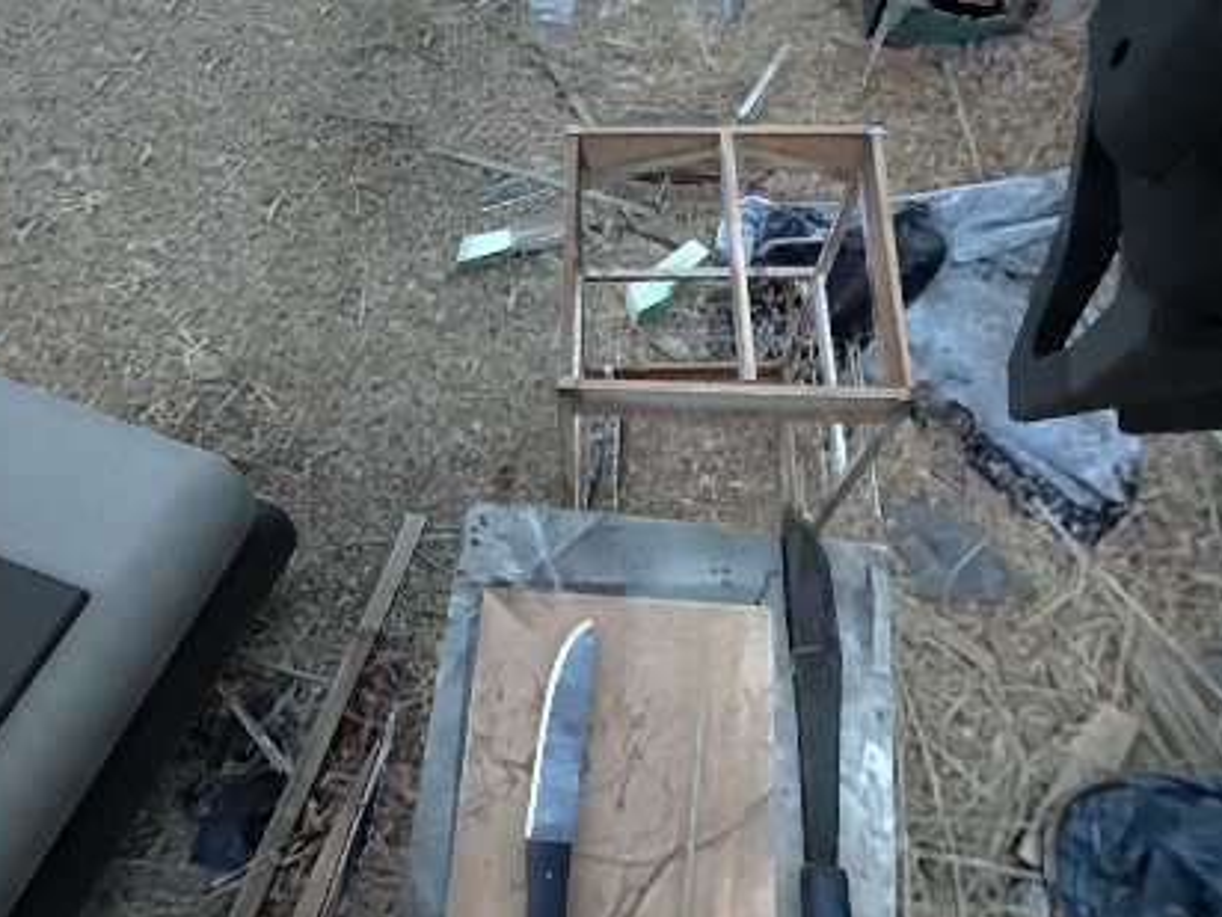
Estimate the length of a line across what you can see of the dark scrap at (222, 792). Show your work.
Physical span: about 7.2 cm
Edges: (195, 777), (269, 819)
Apparent span = sqrt((269 - 195)^2 + (819 - 777)^2) = 85 px
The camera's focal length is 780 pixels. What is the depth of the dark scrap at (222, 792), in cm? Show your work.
Distance from the camera = focal length * physical span / apparent span = 780 * 7.2 / 85 = 66.1 cm
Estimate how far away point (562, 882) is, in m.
0.449
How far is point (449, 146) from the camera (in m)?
1.018
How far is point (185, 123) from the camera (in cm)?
100.7
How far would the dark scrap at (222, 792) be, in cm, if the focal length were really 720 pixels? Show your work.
Distance from the camera = focal length * physical span / apparent span = 720 * 7.2 / 85 = 61.0 cm
